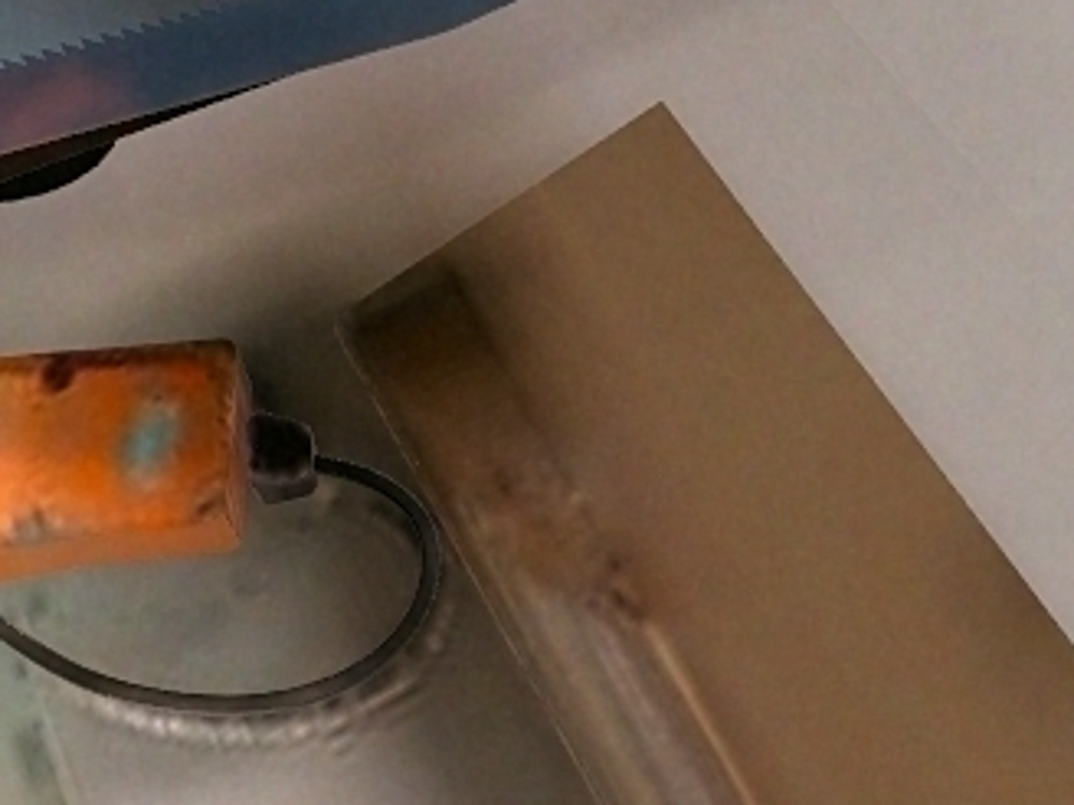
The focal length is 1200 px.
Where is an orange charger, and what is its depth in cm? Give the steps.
Position in the image: (18, 502)
Edge pixels: (53, 350), (78, 568)
Size in pixels = √((78 - 53)² + (568 - 350)²) = 219 px
True size ≈ 10.4 cm
Distance from the camera = focal length · true size / size in pixels = 1200 · 10.4 / 219 = 57.0 cm
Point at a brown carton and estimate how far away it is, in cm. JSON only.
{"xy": [610, 472], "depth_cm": 56.9}
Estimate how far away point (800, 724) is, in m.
0.517
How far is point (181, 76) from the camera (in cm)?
52.2
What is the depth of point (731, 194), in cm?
63.1
